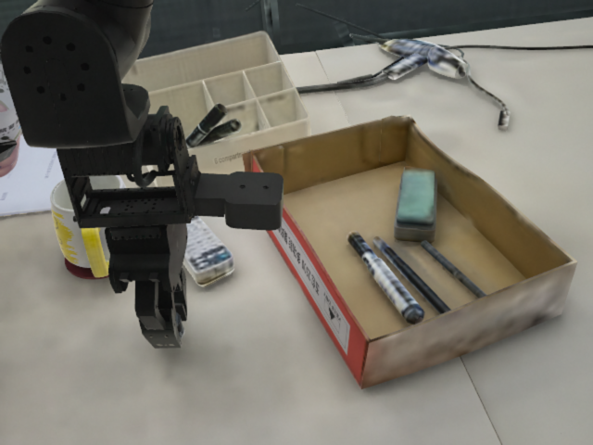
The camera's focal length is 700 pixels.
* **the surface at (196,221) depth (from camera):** 0.837 metres.
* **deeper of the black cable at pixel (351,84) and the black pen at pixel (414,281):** The black cable.
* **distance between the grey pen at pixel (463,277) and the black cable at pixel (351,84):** 0.472 metres.
